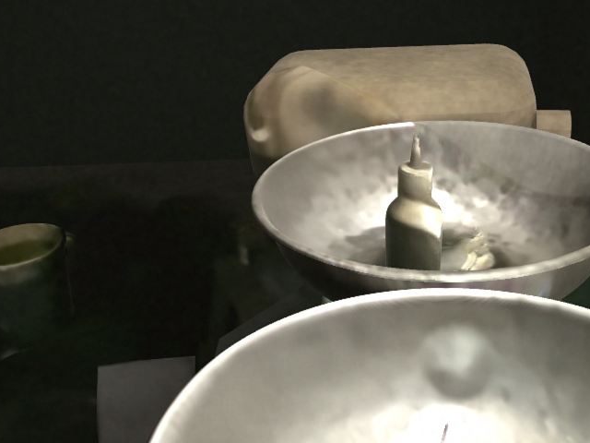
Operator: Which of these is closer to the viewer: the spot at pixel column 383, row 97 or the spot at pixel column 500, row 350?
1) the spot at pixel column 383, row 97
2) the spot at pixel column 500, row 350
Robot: 2
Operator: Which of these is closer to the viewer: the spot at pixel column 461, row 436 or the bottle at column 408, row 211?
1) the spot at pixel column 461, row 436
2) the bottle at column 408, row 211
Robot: 1
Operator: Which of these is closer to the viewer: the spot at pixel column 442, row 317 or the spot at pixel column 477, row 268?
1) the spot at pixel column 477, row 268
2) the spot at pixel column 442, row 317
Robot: 2
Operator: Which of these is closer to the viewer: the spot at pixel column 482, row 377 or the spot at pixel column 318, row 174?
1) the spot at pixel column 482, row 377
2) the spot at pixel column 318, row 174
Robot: 1
